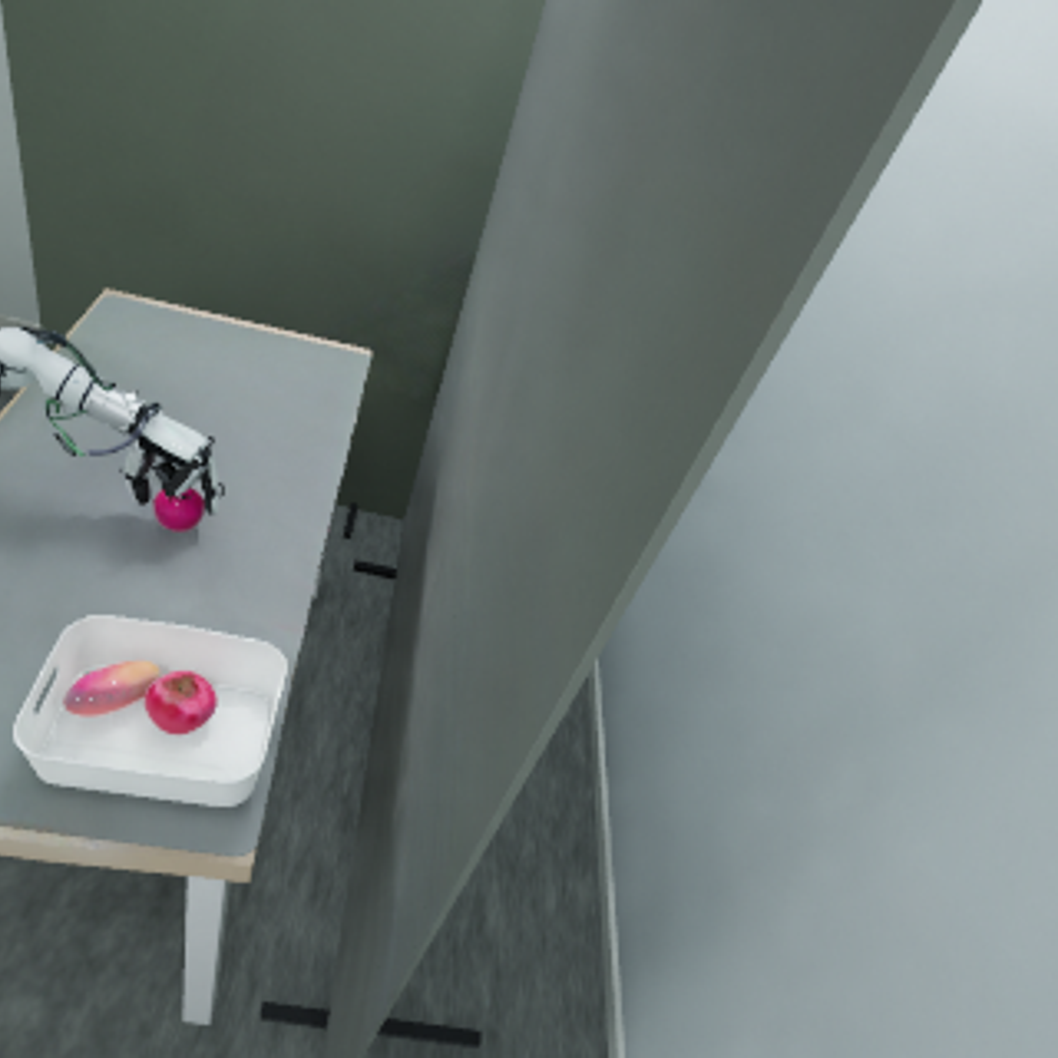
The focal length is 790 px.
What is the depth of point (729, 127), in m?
0.413
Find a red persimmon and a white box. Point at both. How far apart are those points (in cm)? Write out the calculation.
Red persimmon: at (166, 695), depth ≈ 100.1 cm
White box: at (219, 768), depth ≈ 101.8 cm
Difference across the image ≈ 11.5 cm
Depth difference = 101.8 − 100.1 = 1.7 cm
Distance = √(difference across the image² + depth difference²) = √(11.5² + 1.7²) = 11.6 cm
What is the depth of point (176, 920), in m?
1.596
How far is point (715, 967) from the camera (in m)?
1.321
